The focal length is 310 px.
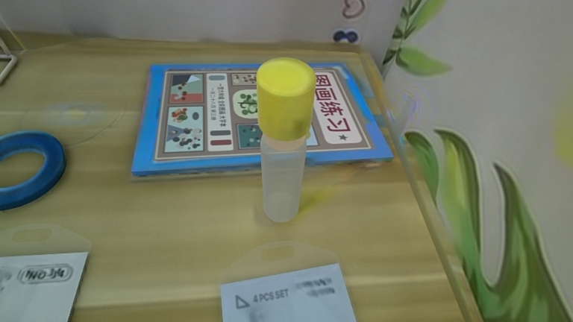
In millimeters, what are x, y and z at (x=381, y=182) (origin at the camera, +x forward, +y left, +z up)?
(261, -81, -19)

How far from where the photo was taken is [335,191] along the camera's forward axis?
0.25 m

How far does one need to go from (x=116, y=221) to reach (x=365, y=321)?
18.4cm

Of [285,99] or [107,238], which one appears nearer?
[285,99]

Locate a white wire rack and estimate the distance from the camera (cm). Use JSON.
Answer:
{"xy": [5, 72], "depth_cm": 30.1}

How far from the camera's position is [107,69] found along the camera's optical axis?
32.1 centimetres

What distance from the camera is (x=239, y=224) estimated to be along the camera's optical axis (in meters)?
0.23

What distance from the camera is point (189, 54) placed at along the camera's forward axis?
348 mm

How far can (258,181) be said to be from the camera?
253mm

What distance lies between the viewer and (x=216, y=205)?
9.32 inches

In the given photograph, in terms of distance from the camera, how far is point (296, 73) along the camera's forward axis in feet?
0.47

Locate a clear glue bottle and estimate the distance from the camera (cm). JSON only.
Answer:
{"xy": [274, 156], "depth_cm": 17.0}

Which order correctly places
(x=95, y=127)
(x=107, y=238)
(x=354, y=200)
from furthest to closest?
(x=95, y=127), (x=354, y=200), (x=107, y=238)

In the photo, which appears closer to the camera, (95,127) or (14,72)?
(95,127)

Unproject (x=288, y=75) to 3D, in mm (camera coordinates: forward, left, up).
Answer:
(141, -1, 39)

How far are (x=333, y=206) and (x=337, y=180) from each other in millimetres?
26

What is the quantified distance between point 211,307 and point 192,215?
2.62 inches

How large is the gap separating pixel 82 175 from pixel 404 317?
0.26 meters

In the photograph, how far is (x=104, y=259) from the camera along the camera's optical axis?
206 millimetres

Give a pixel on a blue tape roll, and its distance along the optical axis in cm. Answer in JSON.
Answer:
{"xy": [23, 142], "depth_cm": 25.0}
